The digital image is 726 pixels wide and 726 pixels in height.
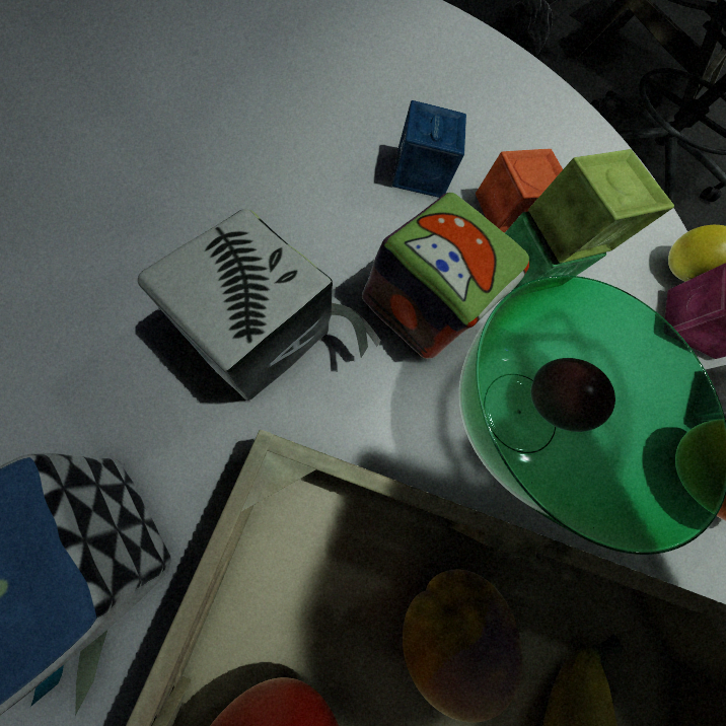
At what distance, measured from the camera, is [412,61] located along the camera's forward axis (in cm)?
36.6

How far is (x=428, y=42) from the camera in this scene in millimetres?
380

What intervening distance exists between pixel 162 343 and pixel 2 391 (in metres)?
0.097

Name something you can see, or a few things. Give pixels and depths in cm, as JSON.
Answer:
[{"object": "toy plum", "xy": [568, 386], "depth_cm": 23.0}, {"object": "mushroom toy cube", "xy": [427, 255], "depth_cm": 19.8}]

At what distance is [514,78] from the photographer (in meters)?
0.384

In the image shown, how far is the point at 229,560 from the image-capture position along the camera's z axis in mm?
213

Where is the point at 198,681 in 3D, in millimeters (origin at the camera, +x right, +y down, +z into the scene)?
(-86, 162, 204)

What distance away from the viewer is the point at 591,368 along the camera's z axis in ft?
0.766

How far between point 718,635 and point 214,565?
0.266 m

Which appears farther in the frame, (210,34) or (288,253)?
(210,34)

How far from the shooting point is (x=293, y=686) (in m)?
0.182

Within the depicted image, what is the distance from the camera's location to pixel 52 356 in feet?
0.766

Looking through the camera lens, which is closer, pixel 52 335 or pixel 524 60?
pixel 52 335

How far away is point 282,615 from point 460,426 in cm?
16.2

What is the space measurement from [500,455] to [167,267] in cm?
20.0

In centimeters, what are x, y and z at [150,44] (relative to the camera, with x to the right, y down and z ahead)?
(-22.9, -35.1, 31.5)

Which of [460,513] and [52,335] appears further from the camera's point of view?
[52,335]

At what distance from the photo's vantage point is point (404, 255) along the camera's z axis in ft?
0.658
